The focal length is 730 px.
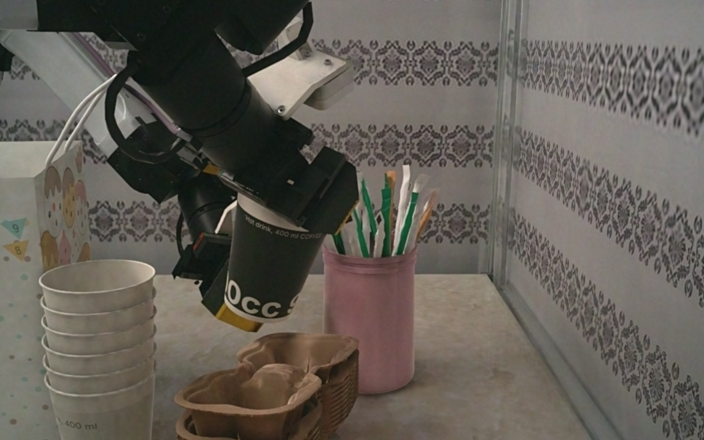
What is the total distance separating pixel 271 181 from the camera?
1.659 ft

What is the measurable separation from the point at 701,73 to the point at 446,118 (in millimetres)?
610

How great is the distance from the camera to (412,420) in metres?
0.74

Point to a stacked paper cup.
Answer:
(94,280)

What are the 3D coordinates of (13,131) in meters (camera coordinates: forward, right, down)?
(1.177, -0.546, -0.144)

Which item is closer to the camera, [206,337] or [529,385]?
[529,385]

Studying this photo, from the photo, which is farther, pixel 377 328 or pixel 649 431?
pixel 377 328

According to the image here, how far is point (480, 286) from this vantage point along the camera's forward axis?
3.685 feet

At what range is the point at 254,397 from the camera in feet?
2.00

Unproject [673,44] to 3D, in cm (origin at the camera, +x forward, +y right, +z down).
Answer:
(64.4, 28.6, -15.6)

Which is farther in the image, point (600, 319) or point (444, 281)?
point (444, 281)

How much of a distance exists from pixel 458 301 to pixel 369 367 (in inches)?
12.52

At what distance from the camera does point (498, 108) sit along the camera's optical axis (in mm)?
1166

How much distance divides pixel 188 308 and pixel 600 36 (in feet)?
2.11

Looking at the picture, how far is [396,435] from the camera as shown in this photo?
0.71m

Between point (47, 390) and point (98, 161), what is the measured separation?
2.118 feet

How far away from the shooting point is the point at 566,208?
0.92 meters

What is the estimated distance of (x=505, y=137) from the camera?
44.88 inches
